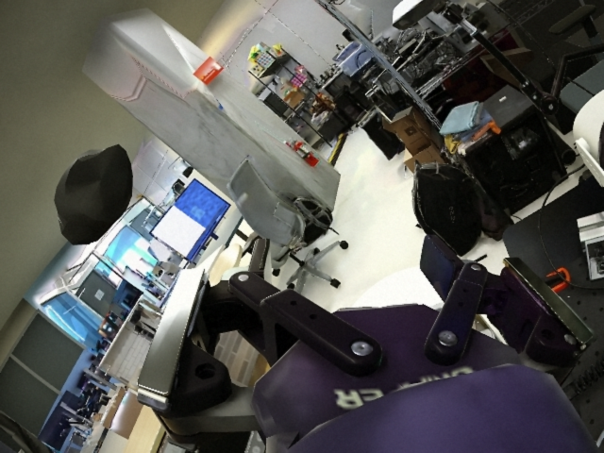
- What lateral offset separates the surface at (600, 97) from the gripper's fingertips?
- right by 36.2 cm
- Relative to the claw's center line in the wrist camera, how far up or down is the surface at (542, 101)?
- up by 12.3 cm
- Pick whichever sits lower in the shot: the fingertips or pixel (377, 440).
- pixel (377, 440)
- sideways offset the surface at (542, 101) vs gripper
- right by 35.2 cm
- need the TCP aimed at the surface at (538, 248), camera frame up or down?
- down
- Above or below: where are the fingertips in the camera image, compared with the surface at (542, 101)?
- below
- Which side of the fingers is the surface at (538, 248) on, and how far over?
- right by 34.9 cm
